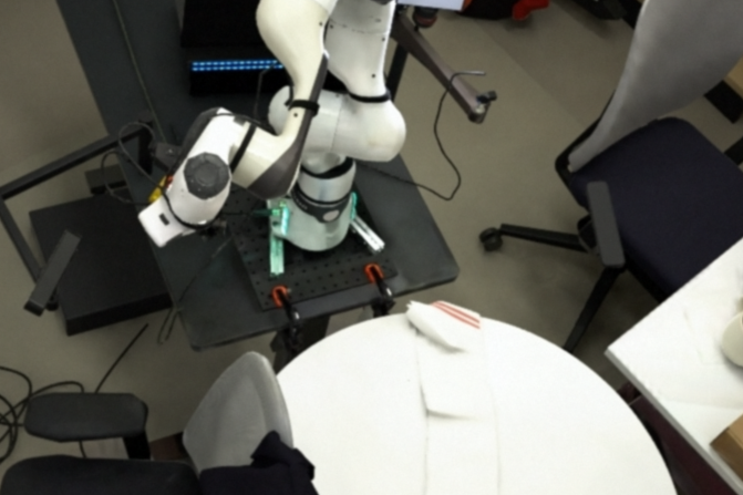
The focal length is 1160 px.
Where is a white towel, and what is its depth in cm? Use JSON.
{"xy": [460, 465], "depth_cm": 228.0}
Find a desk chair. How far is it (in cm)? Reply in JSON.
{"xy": [638, 172], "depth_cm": 309.0}
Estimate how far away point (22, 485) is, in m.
2.394
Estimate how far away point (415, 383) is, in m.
2.363
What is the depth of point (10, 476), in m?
2.406
